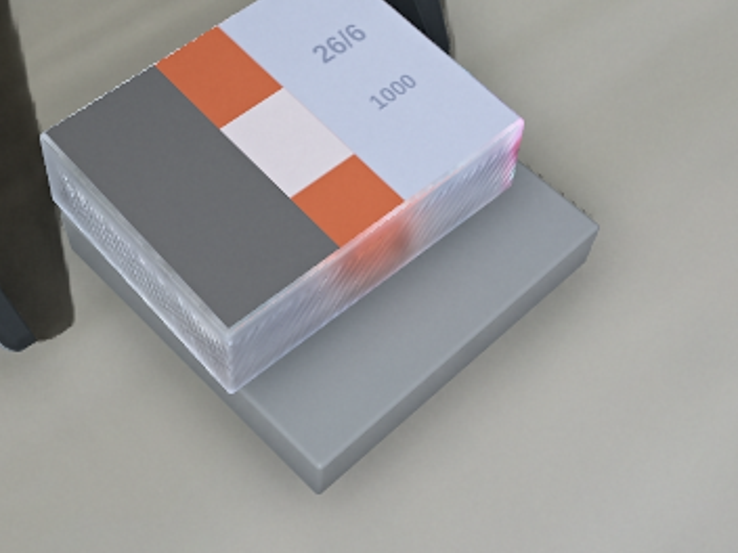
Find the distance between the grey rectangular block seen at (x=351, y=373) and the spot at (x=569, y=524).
The direct distance between the grey rectangular block seen at (x=351, y=373) and the spot at (x=569, y=524) works out to 35 mm.
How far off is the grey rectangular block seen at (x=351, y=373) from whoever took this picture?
From where the picture was taken, the grey rectangular block seen at (x=351, y=373) is about 149 mm away.
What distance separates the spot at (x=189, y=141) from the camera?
In camera coordinates, the spot at (x=189, y=141) has a depth of 153 mm.
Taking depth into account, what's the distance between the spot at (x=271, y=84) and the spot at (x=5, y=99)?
distance from the spot at (x=271, y=84) to the spot at (x=5, y=99) is roughly 52 mm
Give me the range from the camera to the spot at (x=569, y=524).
Measured from the camera, the spot at (x=569, y=524) is 150 mm away.
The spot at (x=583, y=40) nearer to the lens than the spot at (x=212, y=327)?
no
